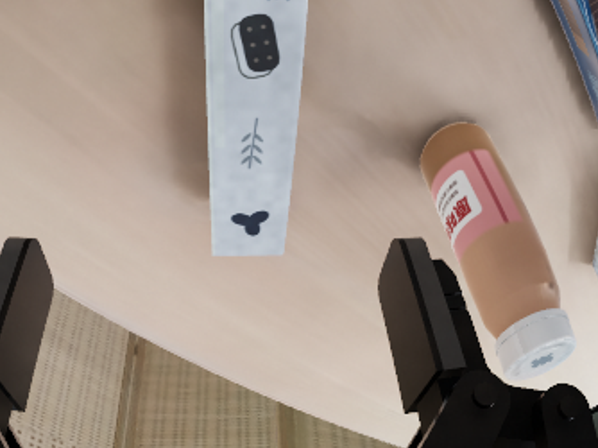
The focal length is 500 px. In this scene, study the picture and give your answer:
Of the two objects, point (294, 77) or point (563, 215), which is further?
point (563, 215)

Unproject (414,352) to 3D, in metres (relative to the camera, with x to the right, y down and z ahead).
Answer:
(0.025, 0.028, 0.106)

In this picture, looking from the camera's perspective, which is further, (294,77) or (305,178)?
(305,178)

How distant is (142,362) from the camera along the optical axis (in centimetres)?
144.6

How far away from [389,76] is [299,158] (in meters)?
0.08

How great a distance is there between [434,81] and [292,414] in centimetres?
133.0

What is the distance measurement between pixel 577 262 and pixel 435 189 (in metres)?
0.26

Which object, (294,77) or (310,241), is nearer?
(294,77)

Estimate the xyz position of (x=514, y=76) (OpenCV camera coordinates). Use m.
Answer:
(0.140, -0.088, 0.290)

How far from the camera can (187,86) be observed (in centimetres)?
27.0

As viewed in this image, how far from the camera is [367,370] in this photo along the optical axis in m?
0.55

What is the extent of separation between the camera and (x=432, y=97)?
0.29 metres

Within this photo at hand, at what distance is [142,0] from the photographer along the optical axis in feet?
0.75

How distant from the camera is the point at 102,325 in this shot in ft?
4.57

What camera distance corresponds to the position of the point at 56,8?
223 mm

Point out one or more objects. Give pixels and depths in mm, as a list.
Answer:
- brown bottle (482, 206): 263 mm

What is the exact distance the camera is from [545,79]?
0.29 metres

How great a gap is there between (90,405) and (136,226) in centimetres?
108.9
